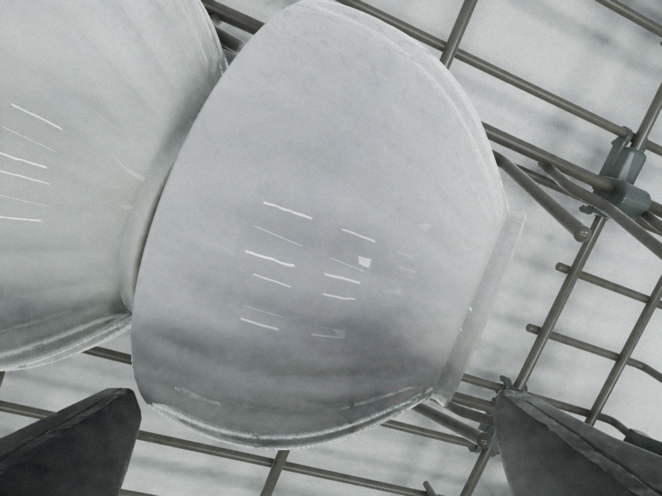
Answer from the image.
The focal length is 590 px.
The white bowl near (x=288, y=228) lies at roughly 108 millimetres from the camera.
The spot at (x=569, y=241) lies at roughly 283 millimetres from the camera.
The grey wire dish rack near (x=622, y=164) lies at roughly 232 millimetres from the camera.
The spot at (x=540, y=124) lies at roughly 264 millimetres from the camera.
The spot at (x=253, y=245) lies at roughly 107 millimetres from the camera.
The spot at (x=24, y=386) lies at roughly 242 millimetres from the camera.
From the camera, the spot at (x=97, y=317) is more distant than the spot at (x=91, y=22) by 20 millimetres.
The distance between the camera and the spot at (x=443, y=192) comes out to 120 millimetres.
